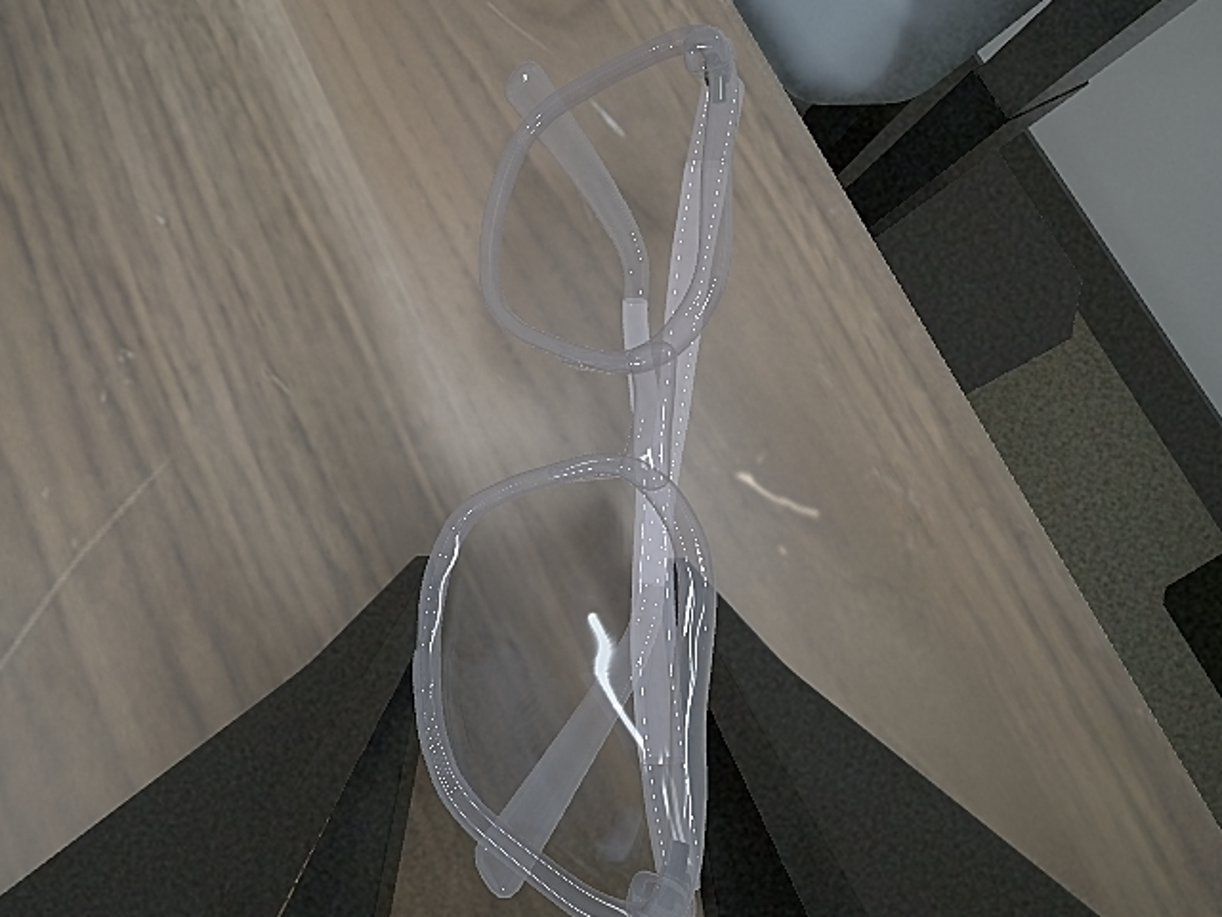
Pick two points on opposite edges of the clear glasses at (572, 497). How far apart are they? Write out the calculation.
Real size ≈ 12.8 cm
Edge pixels: (551, 899), (595, 67)
Size in pixels = √((595 − 551)² + (899 − 67)²) = 833 px
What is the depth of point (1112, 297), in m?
1.02
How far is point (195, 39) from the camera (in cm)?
15.8
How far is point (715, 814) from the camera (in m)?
0.08
